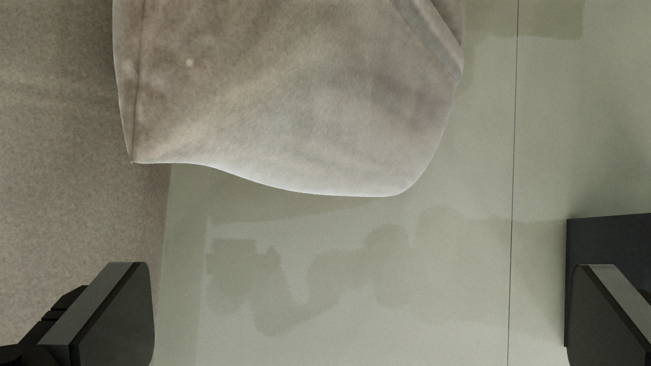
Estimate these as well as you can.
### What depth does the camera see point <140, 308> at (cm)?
14.1

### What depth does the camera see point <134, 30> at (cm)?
27.1

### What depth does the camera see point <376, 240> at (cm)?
77.0

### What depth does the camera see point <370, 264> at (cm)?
76.7

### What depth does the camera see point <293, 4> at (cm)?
30.0

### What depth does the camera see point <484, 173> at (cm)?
79.2

